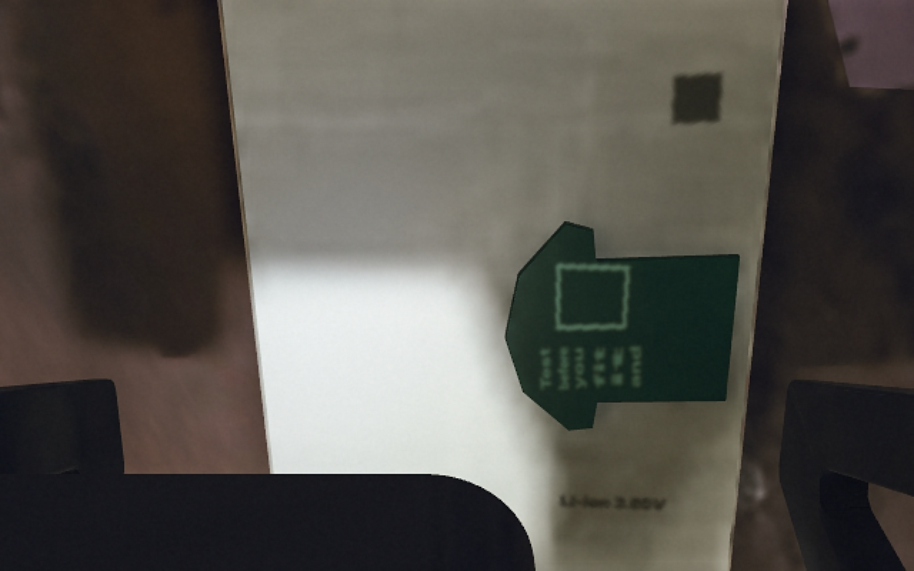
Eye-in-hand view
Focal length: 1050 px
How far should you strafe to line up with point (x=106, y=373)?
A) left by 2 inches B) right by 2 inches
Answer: A
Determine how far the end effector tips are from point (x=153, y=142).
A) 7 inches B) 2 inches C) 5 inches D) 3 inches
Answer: B
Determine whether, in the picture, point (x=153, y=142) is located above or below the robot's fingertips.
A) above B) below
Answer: A
